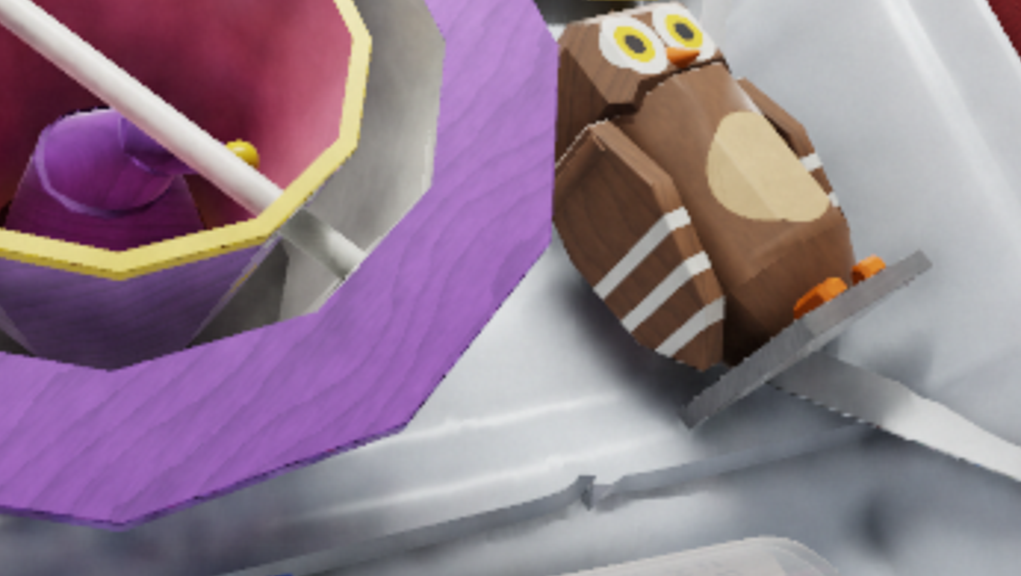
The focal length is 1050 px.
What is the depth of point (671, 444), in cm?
28.8
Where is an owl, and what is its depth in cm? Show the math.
Pixel: (632, 208)
Opposite edges: (582, 21), (812, 351)
Span in pixels = sqrt((812 - 582)^2 + (351 - 21)^2) = 402 px
Real span: about 10.6 cm
Distance from the camera = focal length * real span / span in pixels = 1050 * 10.6 / 402 = 27.7 cm
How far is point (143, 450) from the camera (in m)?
0.15
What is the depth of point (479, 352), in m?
0.30
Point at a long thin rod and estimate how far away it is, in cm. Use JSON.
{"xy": [13, 10], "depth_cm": 18.7}
